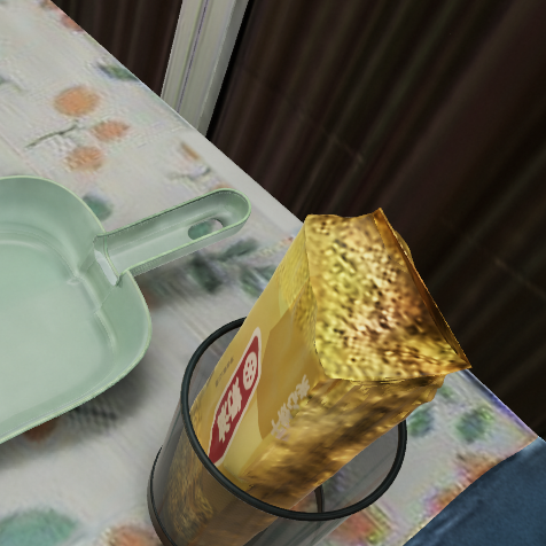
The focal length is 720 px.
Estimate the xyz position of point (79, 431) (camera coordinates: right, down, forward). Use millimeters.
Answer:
(-90, 74, 324)

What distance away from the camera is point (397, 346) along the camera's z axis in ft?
0.623

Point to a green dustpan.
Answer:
(22, 325)

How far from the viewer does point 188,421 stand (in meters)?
0.241

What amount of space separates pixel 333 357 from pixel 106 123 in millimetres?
320

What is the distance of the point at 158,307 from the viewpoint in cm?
38.2

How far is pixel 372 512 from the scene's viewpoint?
33.7 cm

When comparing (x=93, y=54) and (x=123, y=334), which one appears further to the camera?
(x=93, y=54)

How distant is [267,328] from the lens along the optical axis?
0.223 meters

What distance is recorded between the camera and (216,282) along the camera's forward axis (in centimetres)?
40.4

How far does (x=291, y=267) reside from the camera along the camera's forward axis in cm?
21.4

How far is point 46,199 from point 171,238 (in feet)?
0.224

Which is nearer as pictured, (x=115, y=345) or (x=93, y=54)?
(x=115, y=345)

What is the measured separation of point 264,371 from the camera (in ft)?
0.716

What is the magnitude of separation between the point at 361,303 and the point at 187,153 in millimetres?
286

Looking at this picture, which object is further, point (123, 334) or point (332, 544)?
point (123, 334)

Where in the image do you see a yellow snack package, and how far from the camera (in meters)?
(298,352), 0.198 meters

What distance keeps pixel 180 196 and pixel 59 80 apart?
11.8cm

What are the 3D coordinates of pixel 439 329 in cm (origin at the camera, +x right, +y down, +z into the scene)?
(4.3, 1.5, 19.7)
